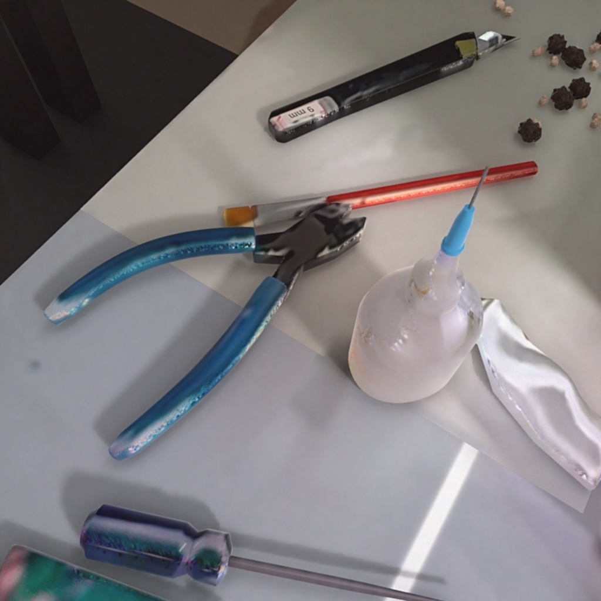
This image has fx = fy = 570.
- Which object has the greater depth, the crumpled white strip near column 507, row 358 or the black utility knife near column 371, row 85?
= black utility knife
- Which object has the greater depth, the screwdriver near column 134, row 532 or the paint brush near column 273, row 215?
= paint brush
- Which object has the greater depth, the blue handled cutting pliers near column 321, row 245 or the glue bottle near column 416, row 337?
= blue handled cutting pliers
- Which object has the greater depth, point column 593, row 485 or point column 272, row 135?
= point column 272, row 135
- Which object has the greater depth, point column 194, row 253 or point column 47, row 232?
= point column 47, row 232
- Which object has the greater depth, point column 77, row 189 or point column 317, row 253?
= point column 77, row 189
